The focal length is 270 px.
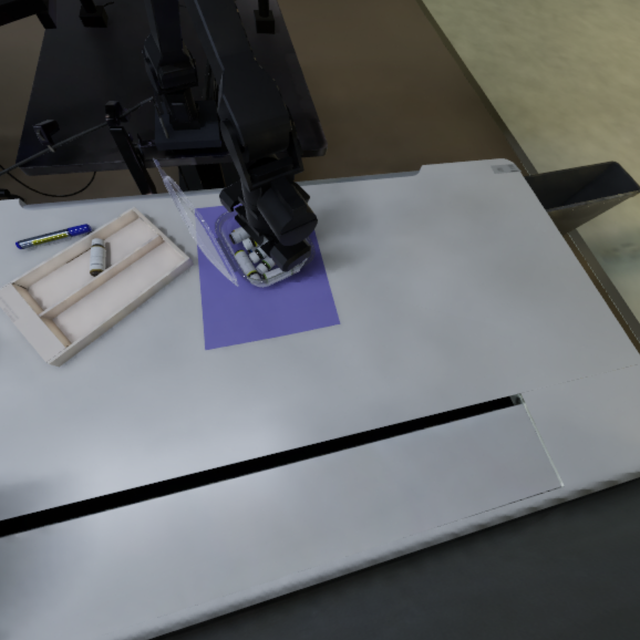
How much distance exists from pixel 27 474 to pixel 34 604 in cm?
16.0

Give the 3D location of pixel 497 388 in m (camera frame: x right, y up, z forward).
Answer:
(0.342, -0.124, 0.546)

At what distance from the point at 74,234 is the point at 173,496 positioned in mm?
531

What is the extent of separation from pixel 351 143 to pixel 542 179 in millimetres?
1080

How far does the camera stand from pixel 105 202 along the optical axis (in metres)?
0.564

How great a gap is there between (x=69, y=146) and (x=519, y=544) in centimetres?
111.3

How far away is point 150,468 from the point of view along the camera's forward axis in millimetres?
429

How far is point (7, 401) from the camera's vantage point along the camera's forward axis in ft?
1.403

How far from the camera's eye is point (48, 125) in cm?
49.6

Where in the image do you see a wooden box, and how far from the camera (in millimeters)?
[59,316], 475 millimeters

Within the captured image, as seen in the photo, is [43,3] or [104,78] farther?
[104,78]

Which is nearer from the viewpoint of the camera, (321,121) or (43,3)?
(43,3)

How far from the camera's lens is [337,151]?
1680 mm

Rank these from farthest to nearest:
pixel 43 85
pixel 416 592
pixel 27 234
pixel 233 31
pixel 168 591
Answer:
pixel 43 85 > pixel 27 234 > pixel 168 591 > pixel 416 592 > pixel 233 31

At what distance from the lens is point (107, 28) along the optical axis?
70.6cm

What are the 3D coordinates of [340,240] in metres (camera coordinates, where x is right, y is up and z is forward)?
(0.048, 0.187, 0.607)

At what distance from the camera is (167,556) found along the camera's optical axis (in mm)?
402

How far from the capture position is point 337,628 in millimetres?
337
